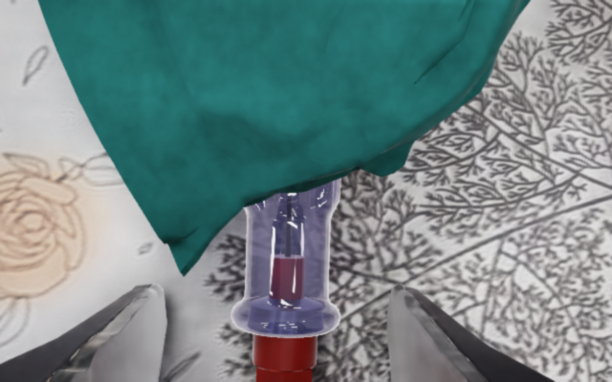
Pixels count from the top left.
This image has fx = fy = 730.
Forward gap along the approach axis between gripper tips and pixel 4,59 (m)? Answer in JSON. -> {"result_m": 0.04}
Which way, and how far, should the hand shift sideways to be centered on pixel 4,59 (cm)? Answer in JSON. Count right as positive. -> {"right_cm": -6}
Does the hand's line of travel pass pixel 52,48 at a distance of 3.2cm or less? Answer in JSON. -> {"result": false}
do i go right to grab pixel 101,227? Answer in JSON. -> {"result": false}
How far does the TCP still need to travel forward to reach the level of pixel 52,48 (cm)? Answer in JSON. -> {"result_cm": 4}
